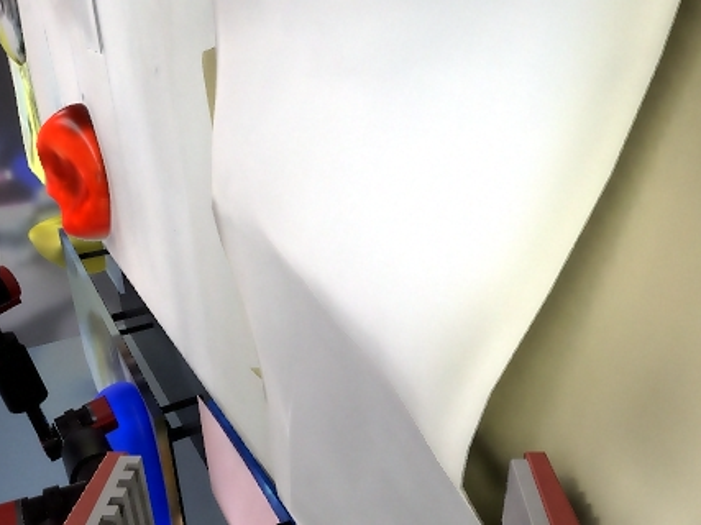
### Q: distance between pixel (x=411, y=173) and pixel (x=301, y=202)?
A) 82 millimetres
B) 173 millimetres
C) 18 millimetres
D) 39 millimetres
A)

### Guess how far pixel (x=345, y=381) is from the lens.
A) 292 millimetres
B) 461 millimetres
A)

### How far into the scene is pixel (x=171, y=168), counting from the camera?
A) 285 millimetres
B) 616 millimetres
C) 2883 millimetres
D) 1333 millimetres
B)

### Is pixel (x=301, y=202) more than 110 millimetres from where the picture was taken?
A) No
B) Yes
B)

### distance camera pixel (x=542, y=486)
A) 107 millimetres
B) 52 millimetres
A)

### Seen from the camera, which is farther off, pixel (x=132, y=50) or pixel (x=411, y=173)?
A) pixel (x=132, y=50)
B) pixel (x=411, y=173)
A)

